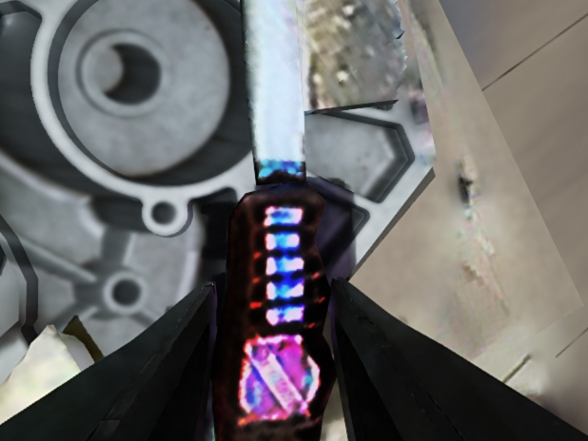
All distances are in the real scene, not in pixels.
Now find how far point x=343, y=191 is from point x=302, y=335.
62 mm.
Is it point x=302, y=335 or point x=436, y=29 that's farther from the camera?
Point x=436, y=29.
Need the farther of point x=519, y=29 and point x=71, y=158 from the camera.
Point x=519, y=29.
